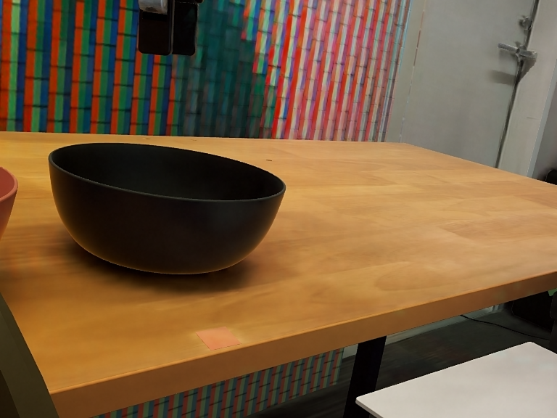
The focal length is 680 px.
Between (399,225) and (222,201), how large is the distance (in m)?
0.336

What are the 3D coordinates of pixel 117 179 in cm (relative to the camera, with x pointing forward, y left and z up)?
(56.1, 13.2, 2.4)

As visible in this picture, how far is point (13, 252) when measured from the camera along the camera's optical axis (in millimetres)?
466

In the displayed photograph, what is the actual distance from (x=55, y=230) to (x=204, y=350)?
0.210m

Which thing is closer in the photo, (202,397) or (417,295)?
(417,295)

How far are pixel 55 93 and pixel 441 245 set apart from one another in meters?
0.737

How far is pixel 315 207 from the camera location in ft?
2.421

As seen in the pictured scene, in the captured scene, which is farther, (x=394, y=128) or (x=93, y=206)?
(x=394, y=128)

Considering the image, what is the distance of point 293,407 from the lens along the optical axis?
5.759 ft

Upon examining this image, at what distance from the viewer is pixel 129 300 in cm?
42.1

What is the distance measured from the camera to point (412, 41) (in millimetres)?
2077

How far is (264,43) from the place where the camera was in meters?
1.415

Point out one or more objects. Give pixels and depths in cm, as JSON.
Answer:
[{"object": "black bowl", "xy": [212, 214], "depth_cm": 43.0}]

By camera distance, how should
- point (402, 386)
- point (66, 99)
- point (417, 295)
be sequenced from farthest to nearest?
point (66, 99) > point (417, 295) > point (402, 386)

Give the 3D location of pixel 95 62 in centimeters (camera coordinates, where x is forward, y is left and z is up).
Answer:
(116.6, 31.3, 25.0)

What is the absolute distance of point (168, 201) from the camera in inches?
16.47

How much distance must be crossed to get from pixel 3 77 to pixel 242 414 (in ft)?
3.245

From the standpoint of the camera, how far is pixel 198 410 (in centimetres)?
154.9
